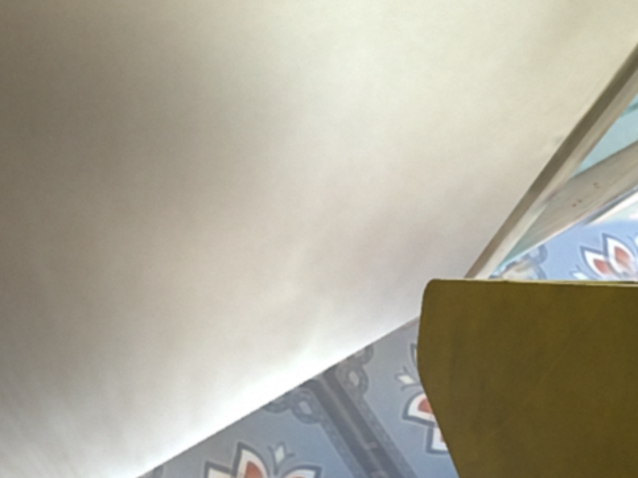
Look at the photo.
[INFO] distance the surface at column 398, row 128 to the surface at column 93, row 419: 444 mm
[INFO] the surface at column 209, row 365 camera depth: 780 mm
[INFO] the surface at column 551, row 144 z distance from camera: 870 mm
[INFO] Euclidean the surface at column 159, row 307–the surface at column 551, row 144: 536 mm
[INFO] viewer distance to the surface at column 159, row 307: 581 mm
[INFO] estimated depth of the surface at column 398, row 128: 582 mm
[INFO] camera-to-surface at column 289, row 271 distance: 698 mm
